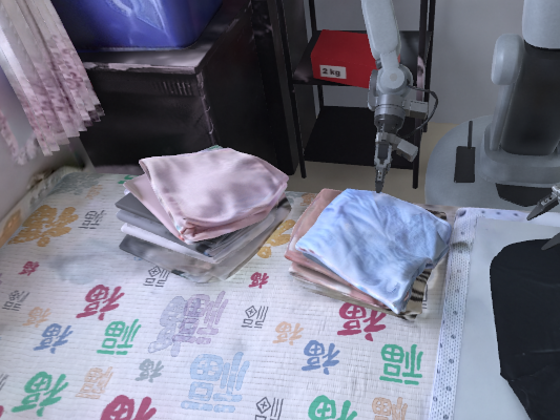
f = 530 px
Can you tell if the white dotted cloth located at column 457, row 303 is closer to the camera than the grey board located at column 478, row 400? No.
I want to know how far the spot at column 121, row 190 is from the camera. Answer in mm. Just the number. 1553
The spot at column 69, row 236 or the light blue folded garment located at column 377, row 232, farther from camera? spot at column 69, row 236
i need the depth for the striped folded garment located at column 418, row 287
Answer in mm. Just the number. 1165
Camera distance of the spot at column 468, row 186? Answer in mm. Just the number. 1611
